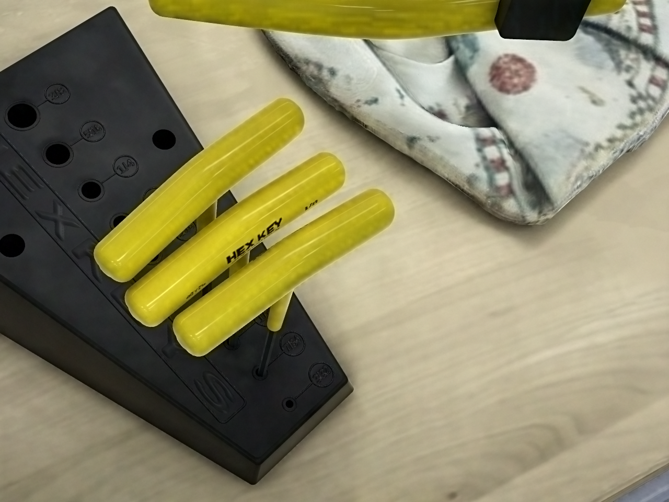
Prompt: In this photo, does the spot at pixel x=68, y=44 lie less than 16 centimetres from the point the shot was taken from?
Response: no

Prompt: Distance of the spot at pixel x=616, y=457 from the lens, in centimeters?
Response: 35.5

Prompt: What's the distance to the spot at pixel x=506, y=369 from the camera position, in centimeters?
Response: 37.1

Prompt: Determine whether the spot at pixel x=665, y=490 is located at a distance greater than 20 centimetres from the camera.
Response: yes

